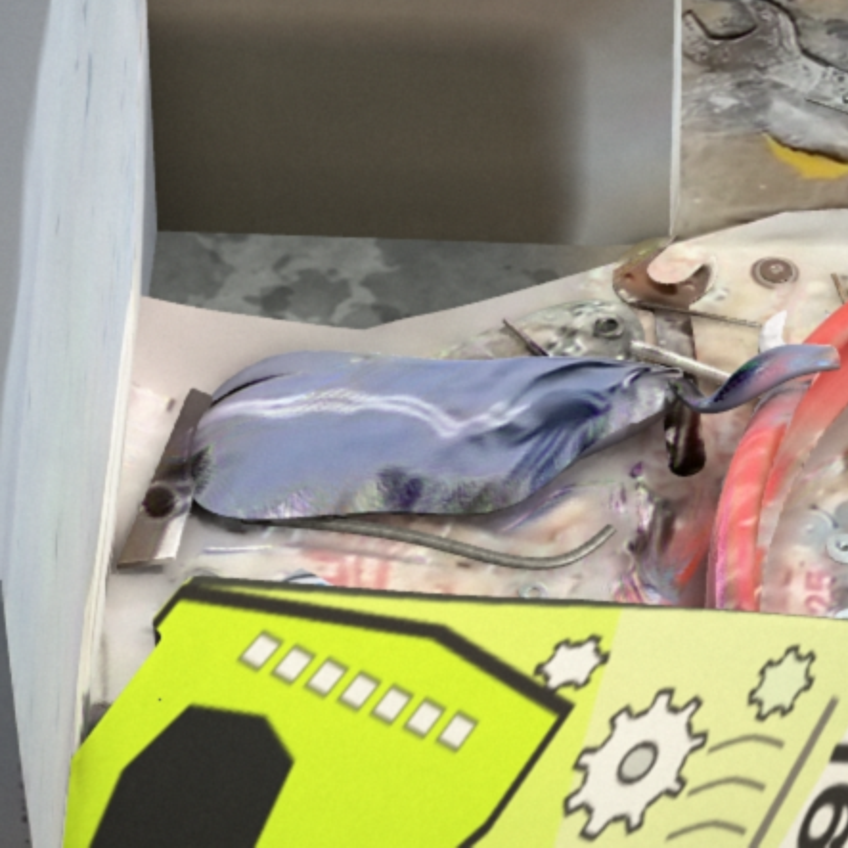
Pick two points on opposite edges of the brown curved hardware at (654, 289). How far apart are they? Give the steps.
Real size ≈ 4.8 cm
Opposite edges: (612, 279), (696, 300)
Size in pixels = √((696 − 612)² + (300 − 279)²) = 87 px
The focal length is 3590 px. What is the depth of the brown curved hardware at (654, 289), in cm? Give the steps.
Depth = focal length × real size ÷ size in pixels = 3590 × 4.8 ÷ 87 = 198.1 cm
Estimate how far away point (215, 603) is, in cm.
171.0
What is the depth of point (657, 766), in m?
1.663
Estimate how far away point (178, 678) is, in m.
1.691
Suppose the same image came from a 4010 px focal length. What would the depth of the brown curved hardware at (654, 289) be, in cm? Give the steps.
Depth = focal length × real size ÷ size in pixels = 4010 × 4.8 ÷ 87 = 221.2 cm
